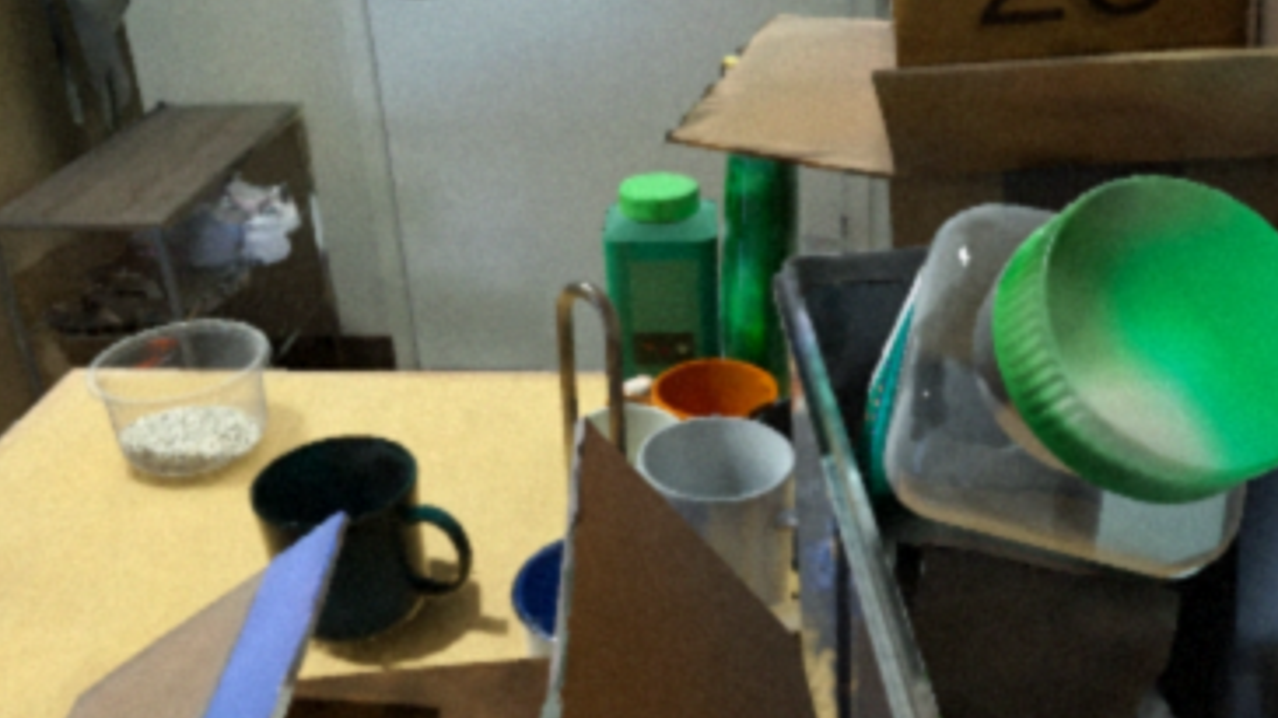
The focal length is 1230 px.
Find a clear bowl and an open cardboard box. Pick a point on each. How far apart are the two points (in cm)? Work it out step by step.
Clear bowl: pixel (173, 401), depth: about 90.6 cm
Open cardboard box: pixel (1101, 29), depth: about 54.2 cm
Difference across the image: about 56.7 cm
Depth difference = 90.6 - 54.2 = 36.4 cm
Distance = sqrt(difference across the image^2 + depth difference^2) = sqrt(56.7^2 + 36.4^2) = 67.4 cm
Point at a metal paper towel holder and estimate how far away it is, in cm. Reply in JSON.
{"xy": [600, 306], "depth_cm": 46.4}
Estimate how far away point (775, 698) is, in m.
0.302
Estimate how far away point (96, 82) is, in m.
2.264
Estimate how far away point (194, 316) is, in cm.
201.3
